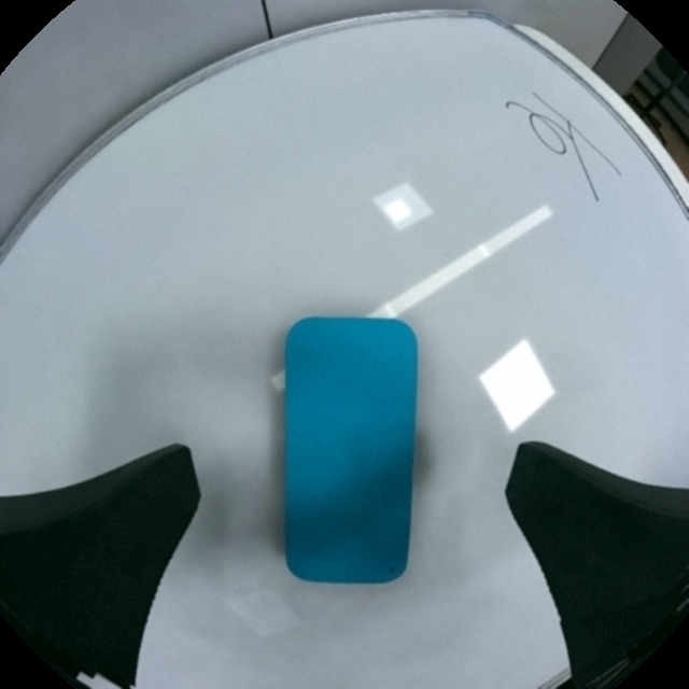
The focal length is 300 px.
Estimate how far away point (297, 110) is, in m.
0.146
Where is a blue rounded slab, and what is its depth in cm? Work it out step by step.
Location: (360, 458)
Edges: (285, 450), (414, 450)
Size in the image = 414 - 285 = 129 px
Real size ~ 4.7 cm
Depth = focal length * real size / size in the image = 300 * 4.7 / 129 = 10.9 cm
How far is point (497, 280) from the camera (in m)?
0.129
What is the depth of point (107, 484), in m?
0.046
